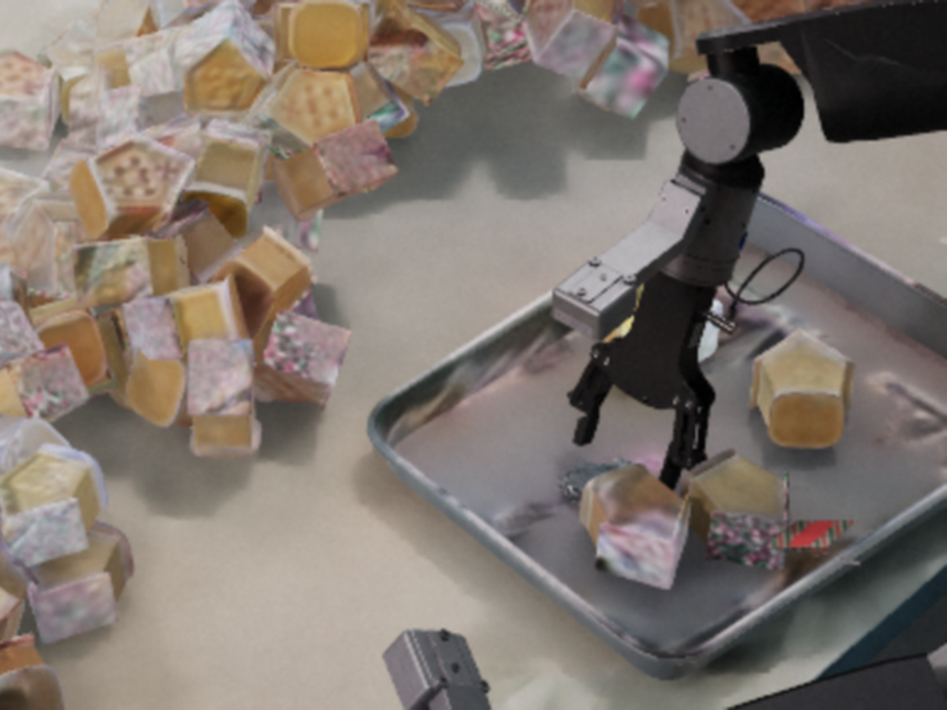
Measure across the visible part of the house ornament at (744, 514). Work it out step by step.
Physical size ≈ 9.5 cm
Opposite edges: (686, 473), (798, 552)
Size in pixels = √((798 - 686)² + (552 - 473)²) = 137 px
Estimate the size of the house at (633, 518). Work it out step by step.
Physical size ≈ 7.9 cm
Opposite edges: (617, 576), (647, 468)
Size in pixels = √((647 - 617)² + (576 - 468)²) = 112 px
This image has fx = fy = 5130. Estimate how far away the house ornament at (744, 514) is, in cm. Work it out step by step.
Distance = focal length · physical size / size in pixels = 5130 · 9.5 / 137 = 355.7 cm
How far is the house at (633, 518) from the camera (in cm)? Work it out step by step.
Distance = focal length · physical size / size in pixels = 5130 · 7.9 / 112 = 361.8 cm
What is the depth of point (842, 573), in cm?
348.5
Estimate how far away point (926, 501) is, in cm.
349.5
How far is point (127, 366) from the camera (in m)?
3.574
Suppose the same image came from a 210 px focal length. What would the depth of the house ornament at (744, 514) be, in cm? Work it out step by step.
Distance = focal length · physical size / size in pixels = 210 · 9.5 / 137 = 14.6 cm
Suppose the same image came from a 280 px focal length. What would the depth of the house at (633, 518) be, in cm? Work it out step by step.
Distance = focal length · physical size / size in pixels = 280 · 7.9 / 112 = 19.8 cm
